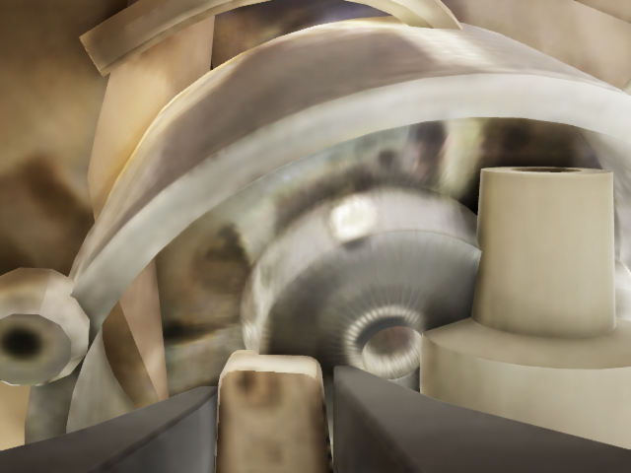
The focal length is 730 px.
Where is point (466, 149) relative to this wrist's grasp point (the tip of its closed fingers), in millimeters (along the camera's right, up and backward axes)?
(24, 35, -1)

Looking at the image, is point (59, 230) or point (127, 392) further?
point (127, 392)

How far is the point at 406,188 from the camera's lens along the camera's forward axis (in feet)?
0.312

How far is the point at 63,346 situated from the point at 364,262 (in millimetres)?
38

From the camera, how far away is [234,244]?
95 millimetres

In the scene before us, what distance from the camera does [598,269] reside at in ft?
0.279

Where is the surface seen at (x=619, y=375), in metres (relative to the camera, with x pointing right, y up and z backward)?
(0.033, -0.015, -0.080)

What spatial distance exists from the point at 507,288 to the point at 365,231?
0.059ft

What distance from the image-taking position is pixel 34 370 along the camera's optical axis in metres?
0.062

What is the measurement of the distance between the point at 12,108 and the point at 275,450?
4.7cm

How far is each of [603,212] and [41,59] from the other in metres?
0.063

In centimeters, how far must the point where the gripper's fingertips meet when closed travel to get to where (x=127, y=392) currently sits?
2.2

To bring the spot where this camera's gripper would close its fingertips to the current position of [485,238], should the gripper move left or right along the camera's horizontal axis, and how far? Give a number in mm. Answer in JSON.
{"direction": "right", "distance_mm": 26}

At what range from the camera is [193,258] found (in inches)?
3.73

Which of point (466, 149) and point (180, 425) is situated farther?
point (466, 149)

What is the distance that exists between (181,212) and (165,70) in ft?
0.098

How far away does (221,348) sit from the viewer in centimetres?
10.3

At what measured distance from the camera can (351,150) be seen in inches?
3.60

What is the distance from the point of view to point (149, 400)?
3.96 inches

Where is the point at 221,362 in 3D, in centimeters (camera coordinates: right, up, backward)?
(-1.3, -1.8, -10.4)

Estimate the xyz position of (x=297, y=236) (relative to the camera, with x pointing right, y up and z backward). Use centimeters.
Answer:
(-0.2, 0.0, -9.2)

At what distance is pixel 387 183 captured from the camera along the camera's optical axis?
9.5cm

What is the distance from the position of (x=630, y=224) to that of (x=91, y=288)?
0.072 meters
